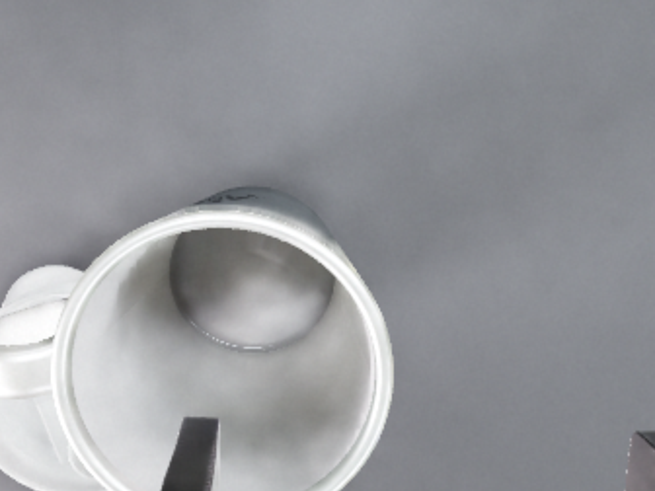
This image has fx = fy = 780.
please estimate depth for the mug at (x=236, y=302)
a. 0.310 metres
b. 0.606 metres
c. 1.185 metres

a. 0.310 metres

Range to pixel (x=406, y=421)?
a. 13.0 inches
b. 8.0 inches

a. 13.0 inches

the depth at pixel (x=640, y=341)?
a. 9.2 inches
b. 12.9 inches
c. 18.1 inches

b. 12.9 inches

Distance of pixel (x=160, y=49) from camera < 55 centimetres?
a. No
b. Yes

b. Yes

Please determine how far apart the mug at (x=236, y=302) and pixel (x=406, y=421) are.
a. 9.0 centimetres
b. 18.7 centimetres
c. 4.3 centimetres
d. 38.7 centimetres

a. 9.0 centimetres

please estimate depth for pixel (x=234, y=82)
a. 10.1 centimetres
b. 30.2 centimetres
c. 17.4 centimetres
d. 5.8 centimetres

b. 30.2 centimetres

